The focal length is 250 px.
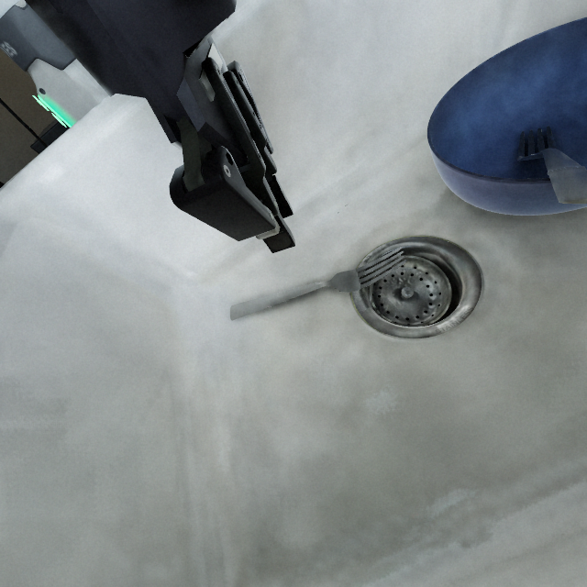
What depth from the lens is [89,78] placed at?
0.339 meters

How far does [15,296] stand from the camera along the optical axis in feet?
0.597

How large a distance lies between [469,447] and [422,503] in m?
0.046

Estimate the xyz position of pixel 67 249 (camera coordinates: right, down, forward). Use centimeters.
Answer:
(-22.0, -4.2, 24.0)

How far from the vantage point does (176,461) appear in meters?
0.200

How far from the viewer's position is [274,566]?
168mm

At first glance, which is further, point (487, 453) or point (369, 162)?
point (369, 162)

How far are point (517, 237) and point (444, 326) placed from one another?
9.9cm

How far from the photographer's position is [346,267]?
278 mm

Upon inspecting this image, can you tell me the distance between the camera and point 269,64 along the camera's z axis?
0.237 metres

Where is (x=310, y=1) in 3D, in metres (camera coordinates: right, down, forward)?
(0.015, -0.257, 0.217)

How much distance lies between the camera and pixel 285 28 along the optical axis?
22.4 centimetres

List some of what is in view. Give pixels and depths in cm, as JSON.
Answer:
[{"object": "large fork", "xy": [345, 281], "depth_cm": 26.7}, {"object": "small fork", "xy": [570, 181], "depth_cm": 13.9}]

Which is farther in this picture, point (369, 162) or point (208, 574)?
point (369, 162)

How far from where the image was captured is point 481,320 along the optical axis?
198mm

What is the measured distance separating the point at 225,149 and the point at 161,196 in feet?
0.703

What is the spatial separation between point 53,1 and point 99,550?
0.824 ft
